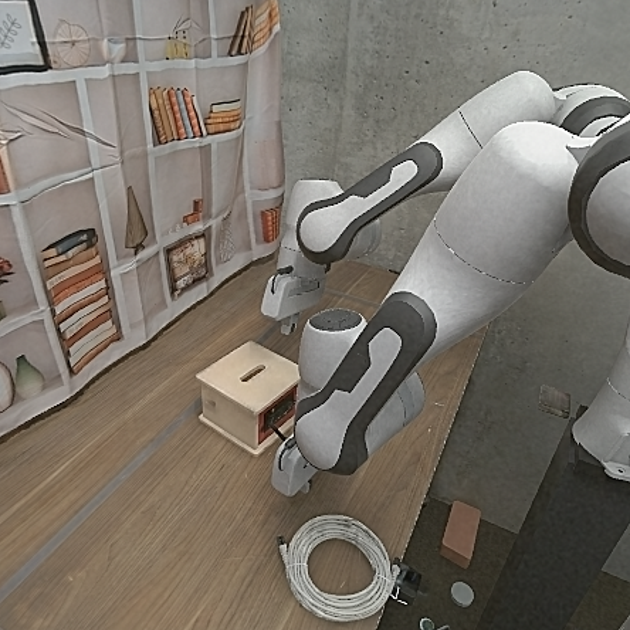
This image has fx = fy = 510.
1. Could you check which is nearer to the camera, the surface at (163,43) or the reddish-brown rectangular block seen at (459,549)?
The surface at (163,43)
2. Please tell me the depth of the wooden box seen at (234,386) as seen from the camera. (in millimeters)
Around 905mm
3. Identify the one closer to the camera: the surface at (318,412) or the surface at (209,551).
The surface at (318,412)
